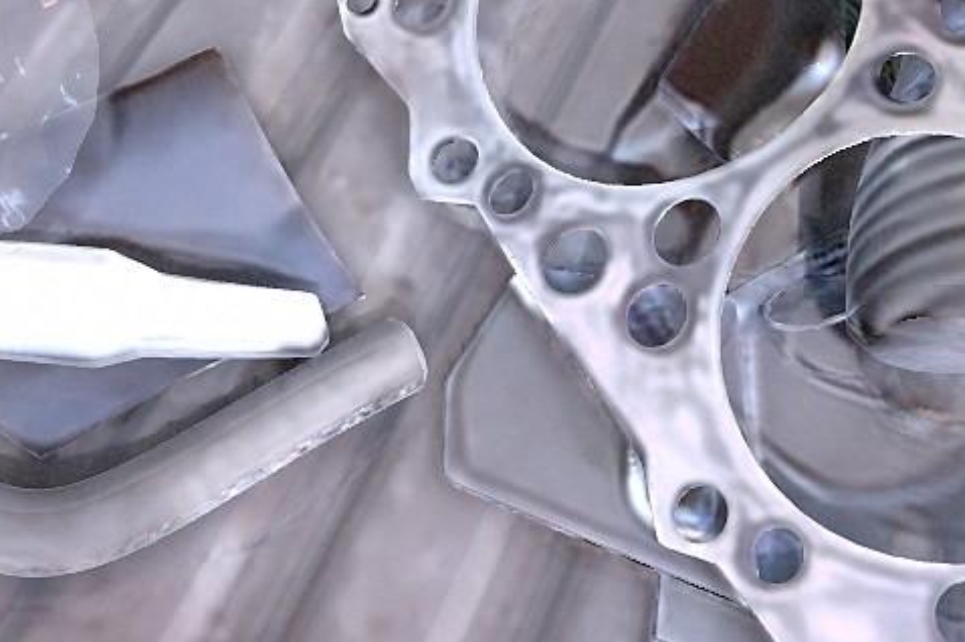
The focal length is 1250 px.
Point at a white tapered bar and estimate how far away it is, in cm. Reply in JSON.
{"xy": [124, 303], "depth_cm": 44.2}
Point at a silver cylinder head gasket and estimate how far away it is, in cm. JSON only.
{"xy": [871, 640], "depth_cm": 43.1}
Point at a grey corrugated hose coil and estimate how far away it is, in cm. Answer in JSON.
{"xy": [961, 243], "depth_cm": 42.8}
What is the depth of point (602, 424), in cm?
46.9
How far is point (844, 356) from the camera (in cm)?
50.1
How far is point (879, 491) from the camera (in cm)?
48.0
